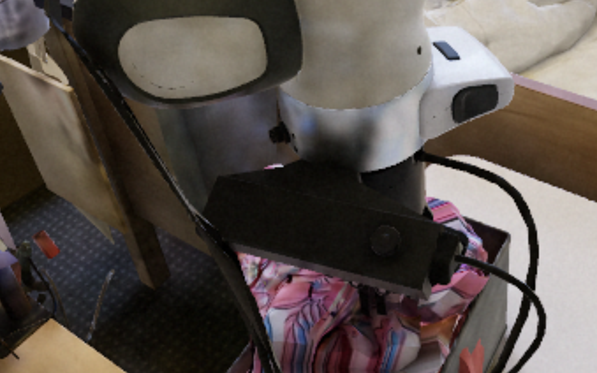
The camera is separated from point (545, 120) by 36.8 in.
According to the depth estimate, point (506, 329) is 29.7 in from the camera.
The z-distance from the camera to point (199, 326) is 77.2 in.
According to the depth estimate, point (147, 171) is 66.9 in from the camera.
